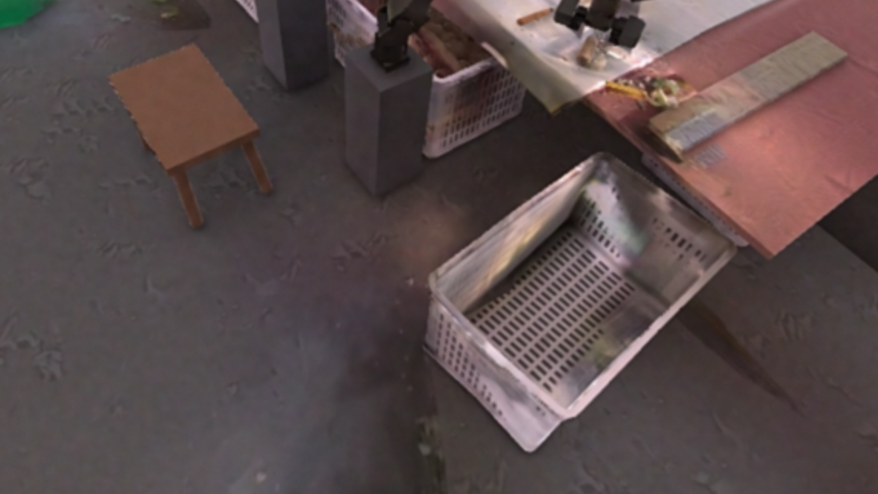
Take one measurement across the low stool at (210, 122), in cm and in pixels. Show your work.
Physical size ≈ 22.0 cm
Edge pixels: (153, 152), (242, 106)
Size in the image = sqrt((242 - 153)^2 + (152 - 106)^2) = 100 px
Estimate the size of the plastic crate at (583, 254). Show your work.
Physical size ≈ 57.7 cm
Edge pixels: (462, 386), (659, 189)
Size in the image = sqrt((659 - 462)^2 + (386 - 189)^2) = 279 px
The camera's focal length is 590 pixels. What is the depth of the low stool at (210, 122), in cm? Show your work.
Depth = focal length * physical size / size in the image = 590 * 22.0 / 100 = 129.8 cm
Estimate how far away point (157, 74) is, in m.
1.41
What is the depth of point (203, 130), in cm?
132.0
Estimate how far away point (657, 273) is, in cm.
135.0
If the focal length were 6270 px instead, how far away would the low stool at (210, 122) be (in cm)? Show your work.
Depth = focal length * physical size / size in the image = 6270 * 22.0 / 100 = 1379.4 cm
